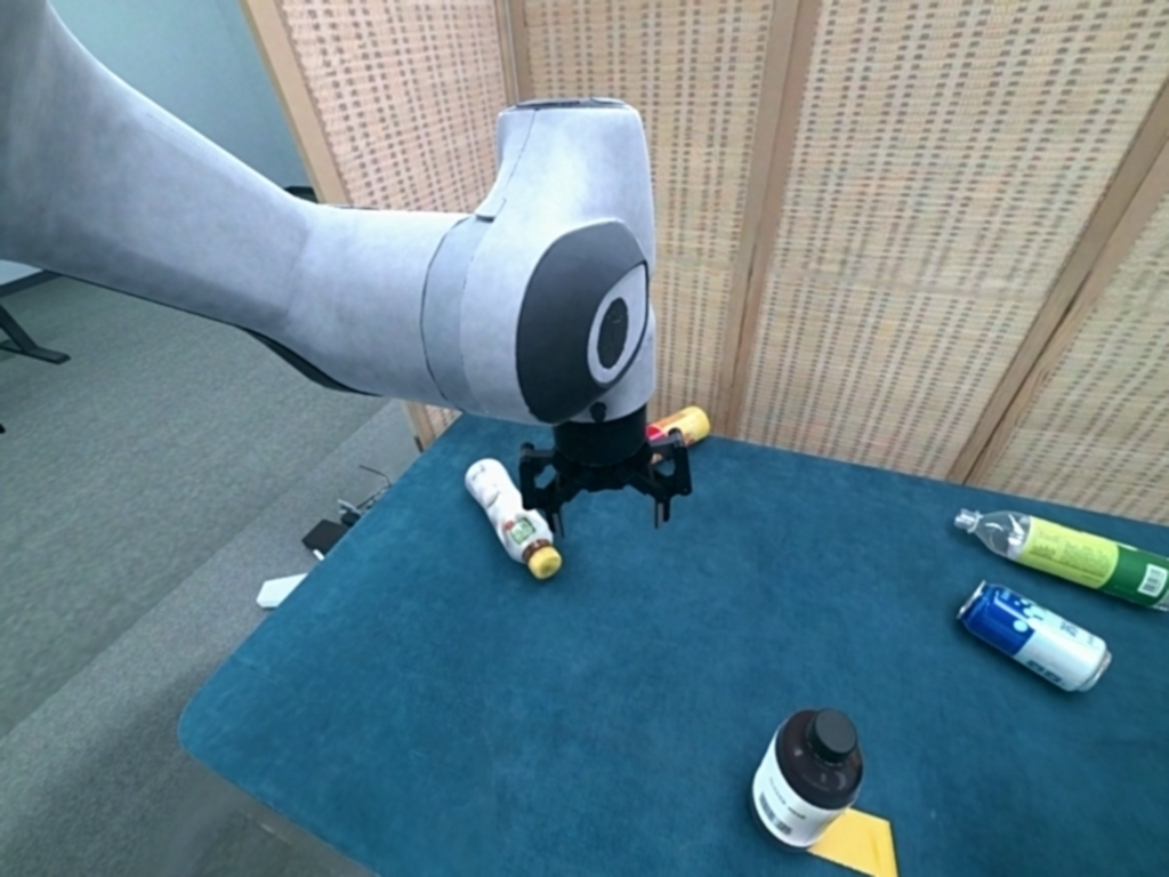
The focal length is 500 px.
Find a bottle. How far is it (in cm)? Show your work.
Position in the image: (1082, 549)
Opposite edges: (1058, 575), (1073, 530)
Size in the image = sqrt((1073 - 1058)^2 + (575 - 530)^2) = 47 px
Actual size ≈ 5.9 cm
Depth = focal length * actual size / size in the image = 500 * 5.9 / 47 = 62.8 cm
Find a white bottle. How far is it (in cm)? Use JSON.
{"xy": [489, 477], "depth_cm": 75.5}
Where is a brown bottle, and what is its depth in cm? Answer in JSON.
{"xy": [813, 787], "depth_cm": 35.4}
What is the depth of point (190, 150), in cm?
16.5
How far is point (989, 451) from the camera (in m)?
0.996
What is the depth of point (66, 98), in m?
0.124
